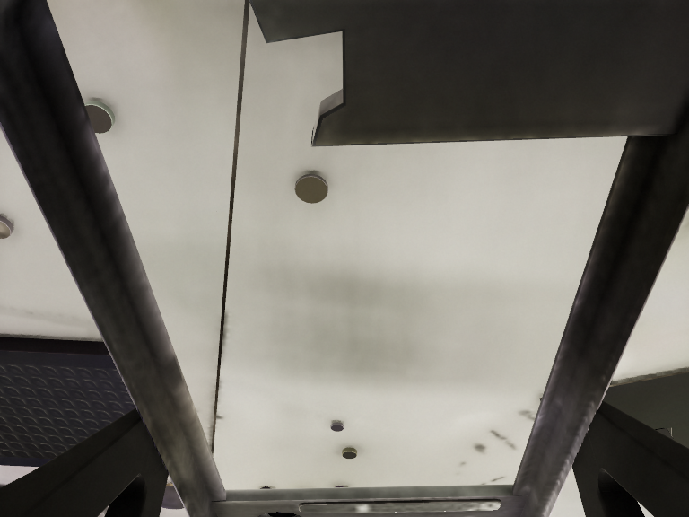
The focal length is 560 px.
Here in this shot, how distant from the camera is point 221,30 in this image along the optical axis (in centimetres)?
12.3

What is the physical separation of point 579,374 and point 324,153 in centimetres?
7.9

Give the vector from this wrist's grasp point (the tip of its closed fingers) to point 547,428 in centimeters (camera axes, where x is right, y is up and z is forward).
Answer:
(3.7, -0.2, 0.1)

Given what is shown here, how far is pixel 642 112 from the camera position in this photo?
0.220ft

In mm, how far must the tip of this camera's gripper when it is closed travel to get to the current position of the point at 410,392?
99

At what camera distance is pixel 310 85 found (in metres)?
0.131

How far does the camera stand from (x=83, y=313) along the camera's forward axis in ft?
0.613

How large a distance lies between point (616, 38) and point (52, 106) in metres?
0.066

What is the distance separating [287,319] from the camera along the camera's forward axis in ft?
0.611

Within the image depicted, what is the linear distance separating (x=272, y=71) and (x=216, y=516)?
10.9cm

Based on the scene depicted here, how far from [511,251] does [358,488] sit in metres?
0.078

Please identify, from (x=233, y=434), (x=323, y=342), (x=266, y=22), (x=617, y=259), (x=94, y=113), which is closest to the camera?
(x=266, y=22)

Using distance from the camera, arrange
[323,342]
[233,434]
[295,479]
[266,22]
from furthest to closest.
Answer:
[295,479], [233,434], [323,342], [266,22]

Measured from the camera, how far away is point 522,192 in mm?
150

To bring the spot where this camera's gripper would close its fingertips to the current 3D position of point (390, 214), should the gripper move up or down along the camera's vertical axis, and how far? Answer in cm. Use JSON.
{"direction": "up", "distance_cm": 4.5}

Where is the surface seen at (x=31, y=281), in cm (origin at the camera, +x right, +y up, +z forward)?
(-9.8, -0.7, 17.7)

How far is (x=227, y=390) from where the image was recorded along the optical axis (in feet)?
0.703

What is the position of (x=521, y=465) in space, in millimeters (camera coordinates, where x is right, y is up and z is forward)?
(40, -47, 128)

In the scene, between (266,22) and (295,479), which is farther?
(295,479)

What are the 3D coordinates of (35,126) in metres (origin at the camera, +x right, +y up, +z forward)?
(-0.036, 0.016, 0.066)

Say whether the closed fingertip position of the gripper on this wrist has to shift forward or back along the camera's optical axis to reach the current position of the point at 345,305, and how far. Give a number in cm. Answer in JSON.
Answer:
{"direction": "forward", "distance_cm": 6.5}

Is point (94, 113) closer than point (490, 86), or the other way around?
point (490, 86)

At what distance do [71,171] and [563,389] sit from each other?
0.092 m

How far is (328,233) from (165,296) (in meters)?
0.059

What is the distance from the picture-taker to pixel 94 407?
0.214 m

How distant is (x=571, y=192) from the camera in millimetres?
149
